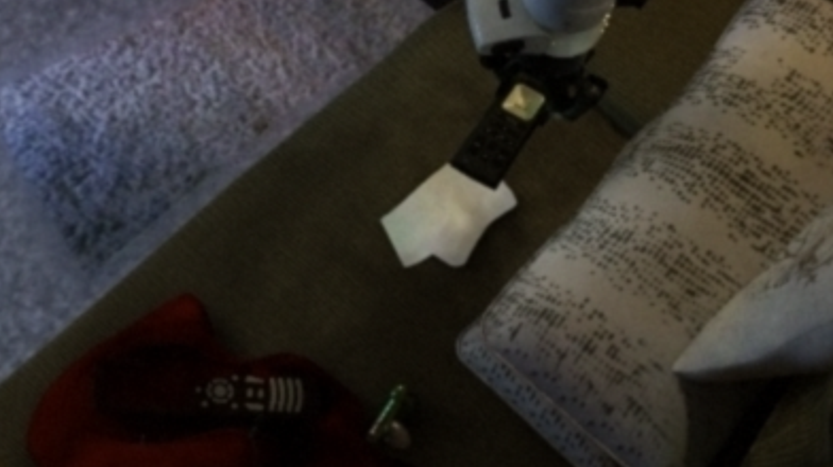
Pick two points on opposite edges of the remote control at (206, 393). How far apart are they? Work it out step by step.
Real span ~ 23.1 cm
Opposite edges: (93, 384), (318, 402)
Apparent span = sqrt((318 - 93)**2 + (402 - 384)**2) = 226 px
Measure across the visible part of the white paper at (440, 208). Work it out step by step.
Real span ~ 9.0 cm
Opposite edges: (421, 185), (473, 247)
Apparent span = sqrt((473 - 421)**2 + (247 - 185)**2) = 81 px
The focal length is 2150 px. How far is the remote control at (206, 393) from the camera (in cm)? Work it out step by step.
Depth = focal length * real span / apparent span = 2150 * 23.1 / 226 = 219.8 cm
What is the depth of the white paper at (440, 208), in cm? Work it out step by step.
Depth = focal length * real span / apparent span = 2150 * 9.0 / 81 = 238.9 cm
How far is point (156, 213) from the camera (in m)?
2.800
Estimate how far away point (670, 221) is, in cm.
215.3
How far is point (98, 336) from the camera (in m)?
2.294
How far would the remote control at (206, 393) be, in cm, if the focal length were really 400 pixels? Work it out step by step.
Depth = focal length * real span / apparent span = 400 * 23.1 / 226 = 40.9 cm
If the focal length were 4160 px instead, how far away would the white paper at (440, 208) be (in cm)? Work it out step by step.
Depth = focal length * real span / apparent span = 4160 * 9.0 / 81 = 462.2 cm
